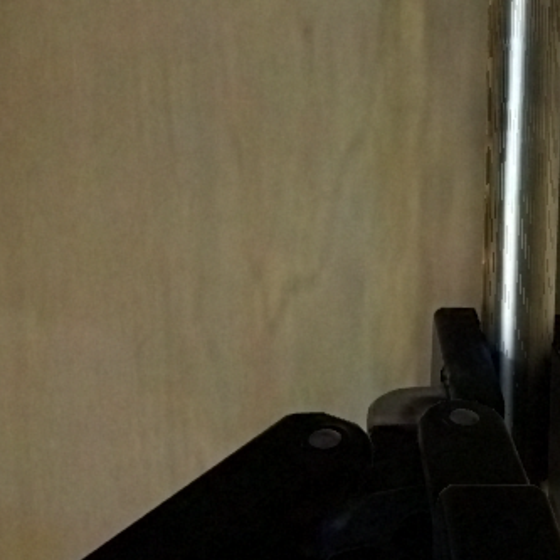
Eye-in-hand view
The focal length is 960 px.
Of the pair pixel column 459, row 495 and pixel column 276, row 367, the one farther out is pixel column 276, row 367.
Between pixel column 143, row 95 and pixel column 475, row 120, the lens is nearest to pixel column 475, row 120.
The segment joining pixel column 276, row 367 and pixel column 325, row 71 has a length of 2.5 inches.
